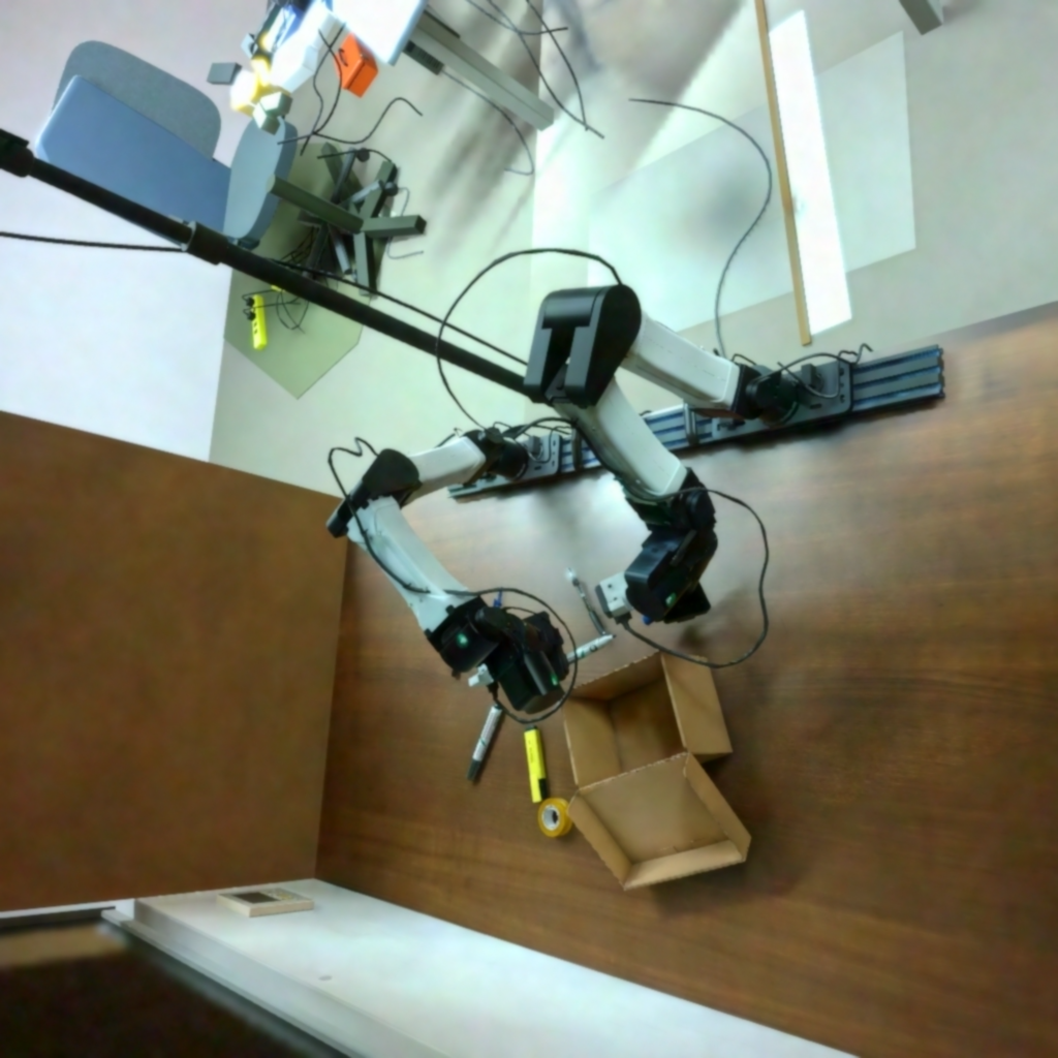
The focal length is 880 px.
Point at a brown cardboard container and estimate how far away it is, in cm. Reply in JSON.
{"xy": [622, 785], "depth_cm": 114.6}
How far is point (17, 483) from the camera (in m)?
1.445
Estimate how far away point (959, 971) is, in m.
0.906
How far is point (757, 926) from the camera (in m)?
1.072
